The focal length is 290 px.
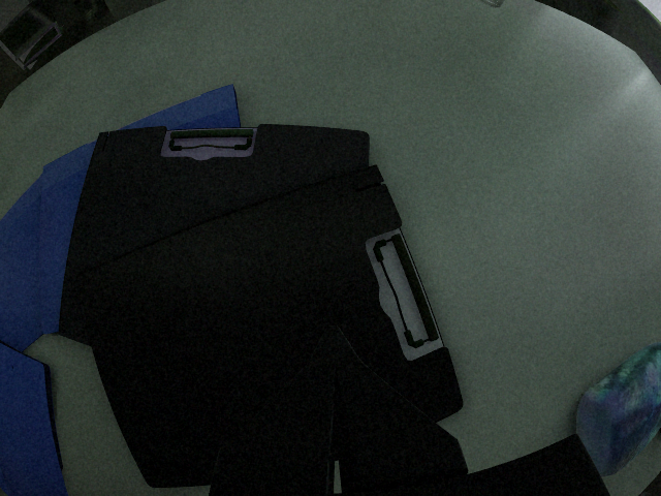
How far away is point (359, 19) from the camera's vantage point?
1.175ft

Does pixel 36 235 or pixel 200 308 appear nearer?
pixel 200 308

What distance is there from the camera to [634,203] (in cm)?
27.4

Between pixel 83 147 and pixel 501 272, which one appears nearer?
pixel 501 272

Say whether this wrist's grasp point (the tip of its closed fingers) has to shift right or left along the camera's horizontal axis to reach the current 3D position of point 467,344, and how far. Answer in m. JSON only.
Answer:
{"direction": "right", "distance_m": 0.121}

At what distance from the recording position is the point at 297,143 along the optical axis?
0.260m

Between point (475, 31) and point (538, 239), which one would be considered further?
point (475, 31)

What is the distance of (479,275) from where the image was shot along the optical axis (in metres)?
0.245

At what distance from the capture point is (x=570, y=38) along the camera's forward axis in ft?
1.332

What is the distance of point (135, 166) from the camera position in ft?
0.817

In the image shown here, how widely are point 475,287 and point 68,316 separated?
41.8 cm

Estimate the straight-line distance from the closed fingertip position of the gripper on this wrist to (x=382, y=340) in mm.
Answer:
114

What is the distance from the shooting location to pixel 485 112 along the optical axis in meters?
0.303

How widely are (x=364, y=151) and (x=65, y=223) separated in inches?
14.32

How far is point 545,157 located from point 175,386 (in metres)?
0.481

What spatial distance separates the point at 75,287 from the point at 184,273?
14.9 centimetres

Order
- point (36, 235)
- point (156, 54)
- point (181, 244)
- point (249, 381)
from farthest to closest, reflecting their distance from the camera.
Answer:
point (156, 54), point (36, 235), point (181, 244), point (249, 381)

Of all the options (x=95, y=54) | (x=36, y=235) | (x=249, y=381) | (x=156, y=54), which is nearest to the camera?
(x=249, y=381)

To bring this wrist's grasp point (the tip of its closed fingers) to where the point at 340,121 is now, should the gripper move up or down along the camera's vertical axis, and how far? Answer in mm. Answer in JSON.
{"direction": "up", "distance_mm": 174}

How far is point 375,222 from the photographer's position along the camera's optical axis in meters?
0.234

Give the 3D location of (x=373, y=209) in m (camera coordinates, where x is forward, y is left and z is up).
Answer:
(0.236, -0.036, 0.032)

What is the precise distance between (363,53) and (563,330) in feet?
1.378

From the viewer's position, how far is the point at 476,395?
214 mm

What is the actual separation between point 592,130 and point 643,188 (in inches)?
6.04

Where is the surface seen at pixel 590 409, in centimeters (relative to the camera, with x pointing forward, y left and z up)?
(17.5, -26.7, -16.6)

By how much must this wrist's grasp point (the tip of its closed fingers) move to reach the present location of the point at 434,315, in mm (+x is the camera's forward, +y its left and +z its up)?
(121, -90, -23)

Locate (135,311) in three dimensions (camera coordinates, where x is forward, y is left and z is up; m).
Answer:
(0.212, 0.174, -0.057)
